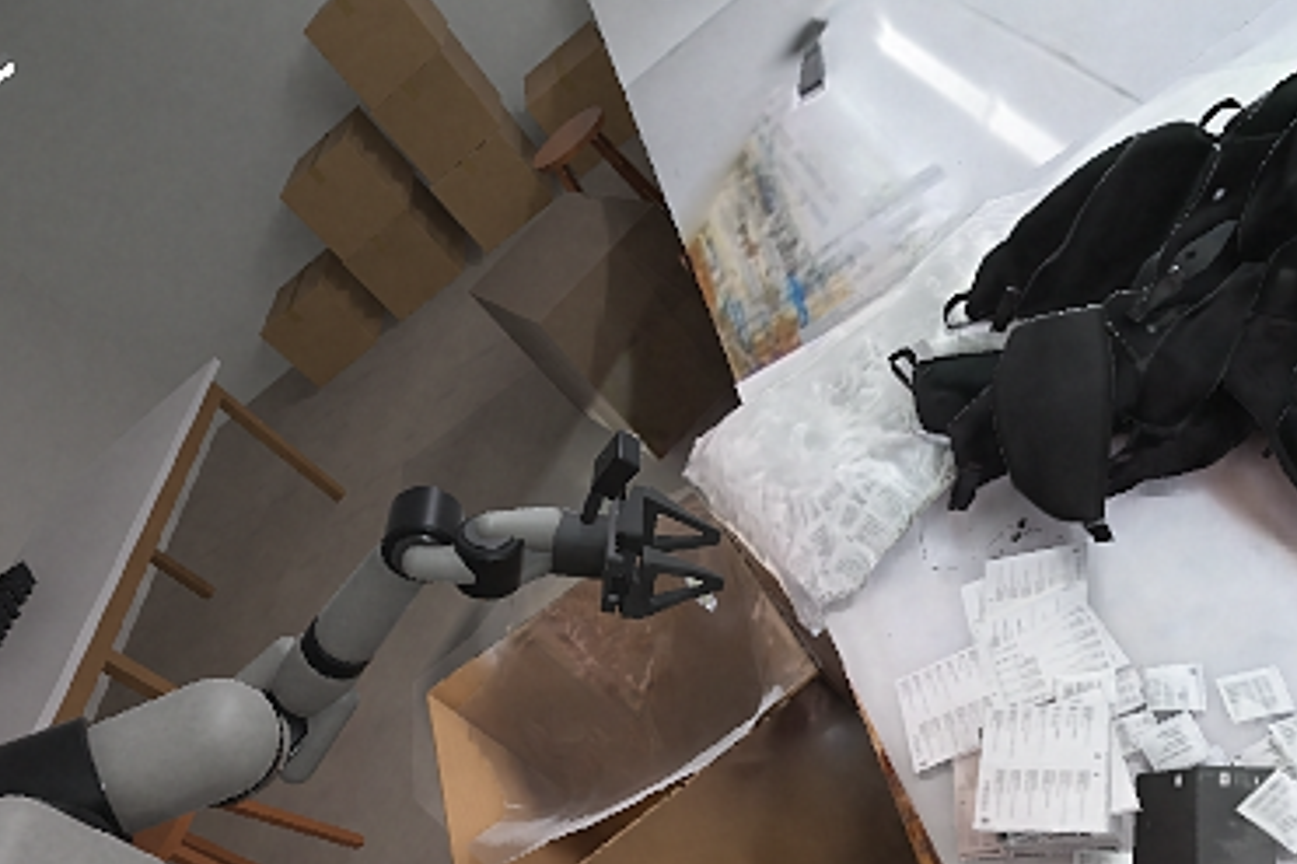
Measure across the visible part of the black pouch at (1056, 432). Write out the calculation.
Real size: about 18.5 cm
Endpoints: (1046, 513), (1074, 308)
Size in the image = sqrt((1074 - 1046)^2 + (513 - 308)^2) = 207 px
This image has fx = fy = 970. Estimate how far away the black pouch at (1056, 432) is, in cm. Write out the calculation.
Depth = focal length * real size / size in the image = 970 * 18.5 / 207 = 86.7 cm
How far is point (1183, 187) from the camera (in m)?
0.90
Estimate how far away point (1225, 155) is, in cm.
87.5
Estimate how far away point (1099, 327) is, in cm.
85.2
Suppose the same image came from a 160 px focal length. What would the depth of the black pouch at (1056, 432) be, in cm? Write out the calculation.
Depth = focal length * real size / size in the image = 160 * 18.5 / 207 = 14.3 cm
